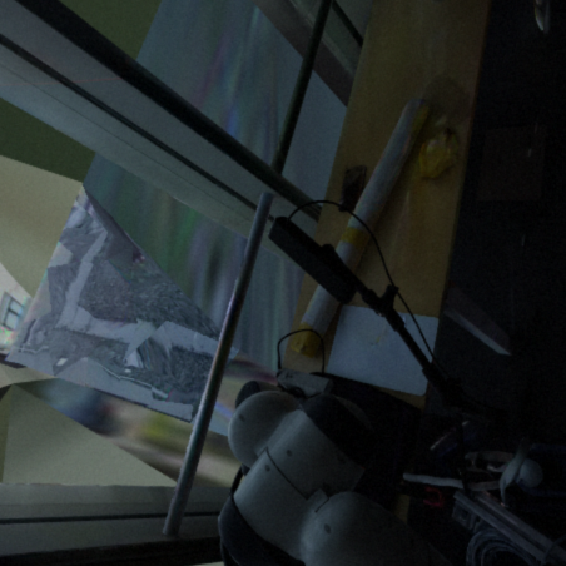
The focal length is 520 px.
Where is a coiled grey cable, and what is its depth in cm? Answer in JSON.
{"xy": [516, 550], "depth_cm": 93.3}
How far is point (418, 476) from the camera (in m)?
1.065
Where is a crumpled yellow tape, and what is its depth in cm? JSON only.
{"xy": [437, 159], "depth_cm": 151.0}
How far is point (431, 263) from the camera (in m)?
1.408
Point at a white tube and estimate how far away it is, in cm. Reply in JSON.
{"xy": [400, 150], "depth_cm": 155.0}
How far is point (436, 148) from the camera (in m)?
1.524
